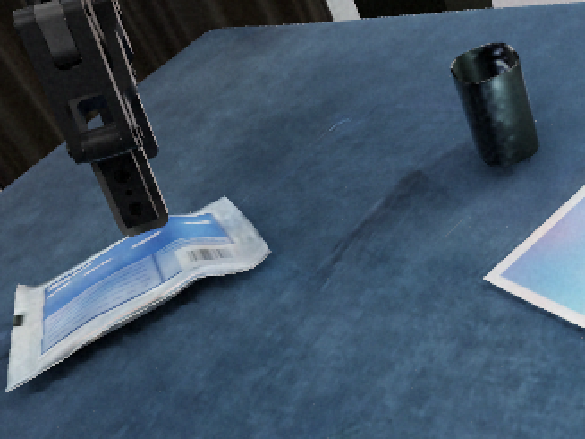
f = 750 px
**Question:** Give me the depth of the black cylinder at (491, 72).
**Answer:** 15.0 inches

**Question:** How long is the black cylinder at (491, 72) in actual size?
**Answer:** 2.4 inches

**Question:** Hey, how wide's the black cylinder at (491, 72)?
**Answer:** 1.2 inches

